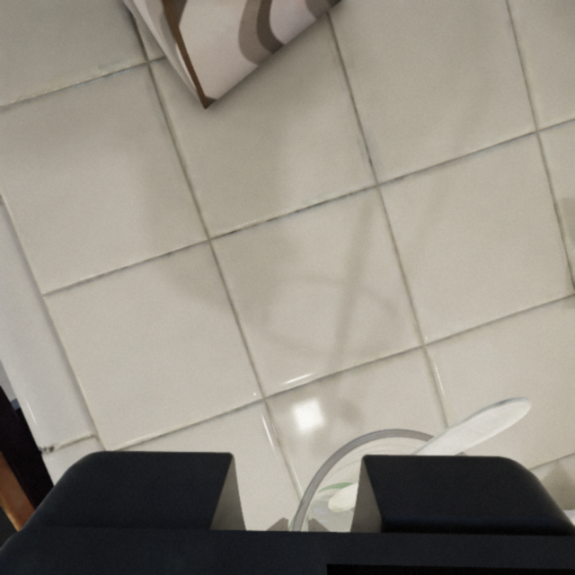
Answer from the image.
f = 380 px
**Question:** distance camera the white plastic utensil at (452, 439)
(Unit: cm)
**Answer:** 13.7

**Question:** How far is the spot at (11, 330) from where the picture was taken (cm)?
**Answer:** 23.5

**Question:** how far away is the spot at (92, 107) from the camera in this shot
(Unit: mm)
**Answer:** 226

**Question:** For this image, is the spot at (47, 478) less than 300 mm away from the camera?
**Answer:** no

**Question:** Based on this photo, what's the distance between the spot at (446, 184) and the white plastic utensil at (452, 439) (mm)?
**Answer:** 167

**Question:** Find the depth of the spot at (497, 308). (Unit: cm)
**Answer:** 25.5

